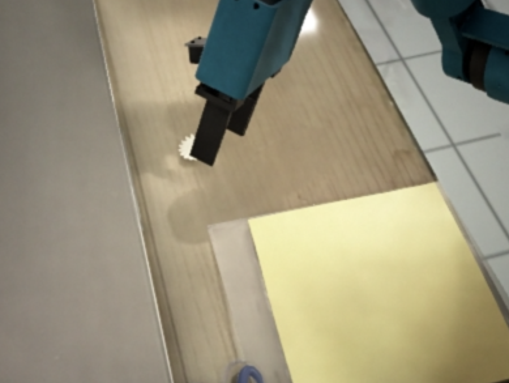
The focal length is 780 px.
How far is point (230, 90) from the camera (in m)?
0.647
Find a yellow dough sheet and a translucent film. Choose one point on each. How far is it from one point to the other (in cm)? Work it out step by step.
Yellow dough sheet: at (367, 262), depth ≈ 78.0 cm
Translucent film: at (252, 314), depth ≈ 74.5 cm
Gap in the image plane ≈ 12.2 cm
Depth gap = 78.0 - 74.5 = 3.5 cm
Straight-line distance = sqrt(gap in the image plane^2 + depth gap^2) = sqrt(12.2^2 + 3.5^2) = 12.7 cm
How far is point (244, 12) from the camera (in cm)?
61.4
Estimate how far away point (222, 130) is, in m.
0.693
